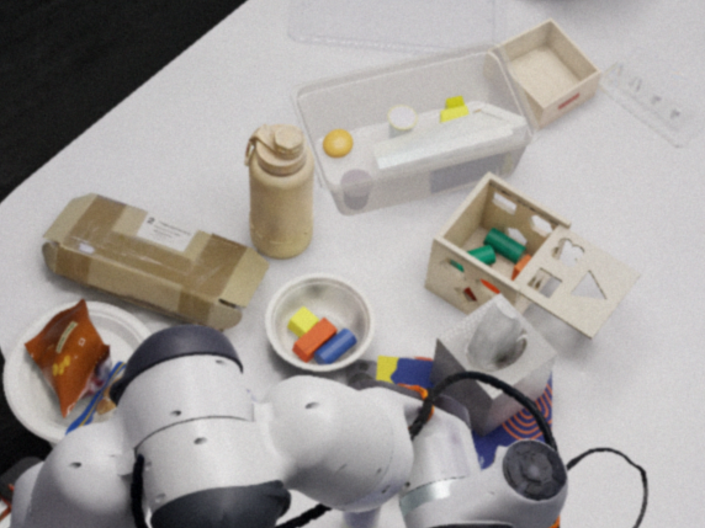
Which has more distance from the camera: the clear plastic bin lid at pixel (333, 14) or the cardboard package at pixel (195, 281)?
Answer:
the clear plastic bin lid
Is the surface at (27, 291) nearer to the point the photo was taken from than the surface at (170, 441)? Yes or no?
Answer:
no
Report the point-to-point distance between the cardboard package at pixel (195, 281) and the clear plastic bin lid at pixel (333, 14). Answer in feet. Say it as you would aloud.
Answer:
two feet
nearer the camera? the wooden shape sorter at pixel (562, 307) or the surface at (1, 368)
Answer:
the wooden shape sorter at pixel (562, 307)
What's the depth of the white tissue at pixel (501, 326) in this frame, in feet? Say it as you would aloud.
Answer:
six feet
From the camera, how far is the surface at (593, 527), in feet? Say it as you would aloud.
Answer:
six feet
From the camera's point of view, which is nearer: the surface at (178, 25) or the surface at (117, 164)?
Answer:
the surface at (117, 164)
